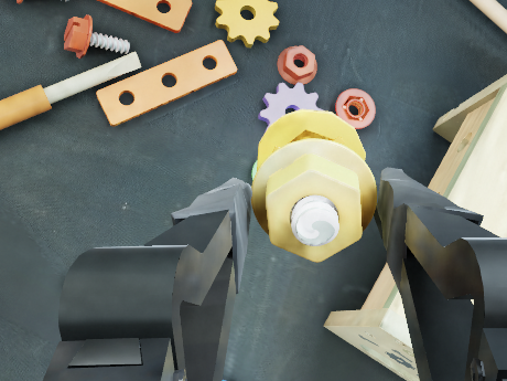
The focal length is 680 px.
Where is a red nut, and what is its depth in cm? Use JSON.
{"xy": [364, 122], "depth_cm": 56.2}
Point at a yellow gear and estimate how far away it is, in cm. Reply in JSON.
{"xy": [259, 1], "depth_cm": 57.0}
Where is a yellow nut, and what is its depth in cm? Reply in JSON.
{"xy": [321, 160], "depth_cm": 17.7}
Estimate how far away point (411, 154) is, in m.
0.580
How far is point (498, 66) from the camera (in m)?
0.621
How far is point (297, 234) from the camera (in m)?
0.171
